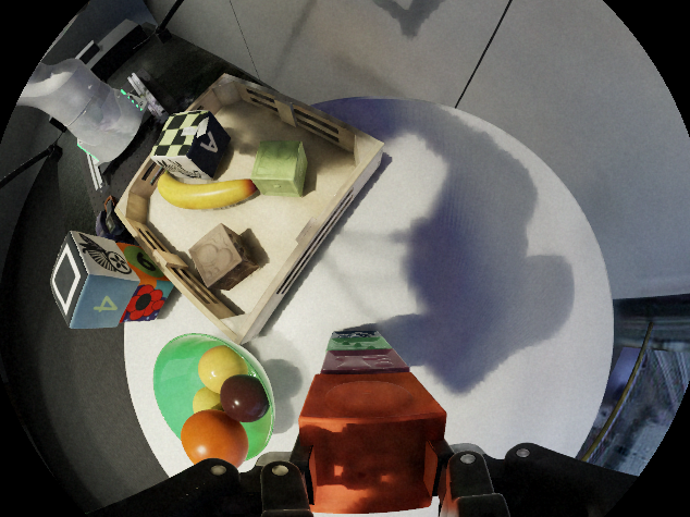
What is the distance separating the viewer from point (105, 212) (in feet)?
1.08

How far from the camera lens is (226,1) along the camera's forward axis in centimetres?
84.8

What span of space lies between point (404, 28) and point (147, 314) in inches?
38.05

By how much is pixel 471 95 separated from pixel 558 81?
0.988 ft

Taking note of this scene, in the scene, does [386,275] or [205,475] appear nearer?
[205,475]

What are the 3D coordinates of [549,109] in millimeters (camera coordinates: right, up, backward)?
(538, 394, -423)

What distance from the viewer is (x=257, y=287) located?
0.30 m

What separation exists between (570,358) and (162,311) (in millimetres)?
654

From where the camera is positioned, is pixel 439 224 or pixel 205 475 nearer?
pixel 205 475

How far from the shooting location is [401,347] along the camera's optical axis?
0.29 m

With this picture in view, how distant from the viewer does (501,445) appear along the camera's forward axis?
0.26m

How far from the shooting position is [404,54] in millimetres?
647

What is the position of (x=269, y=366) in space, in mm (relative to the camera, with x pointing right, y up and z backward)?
(-95, -135, -287)

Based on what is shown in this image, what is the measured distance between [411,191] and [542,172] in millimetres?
260

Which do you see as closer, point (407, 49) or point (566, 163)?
point (566, 163)

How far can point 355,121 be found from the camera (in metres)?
0.34

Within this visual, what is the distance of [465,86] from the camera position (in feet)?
1.94
